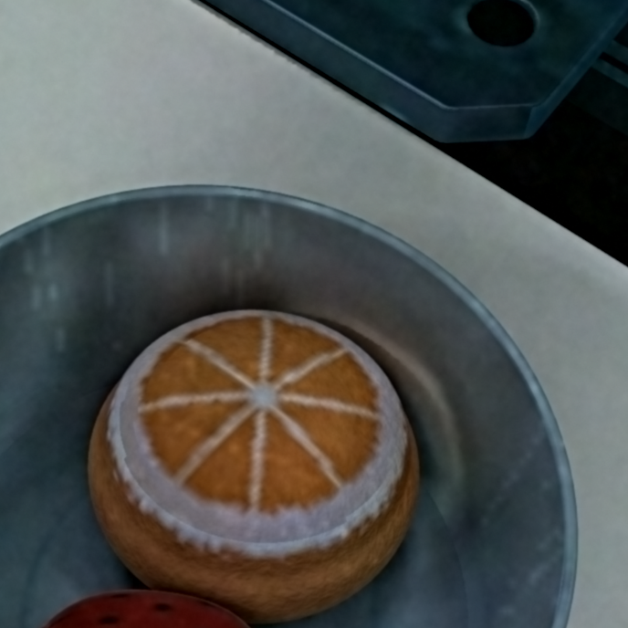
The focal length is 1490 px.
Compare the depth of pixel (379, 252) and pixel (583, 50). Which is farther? pixel (583, 50)
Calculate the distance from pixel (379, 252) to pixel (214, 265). 3.3 cm
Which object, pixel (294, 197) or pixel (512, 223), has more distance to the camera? pixel (512, 223)
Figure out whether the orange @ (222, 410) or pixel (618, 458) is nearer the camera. the orange @ (222, 410)
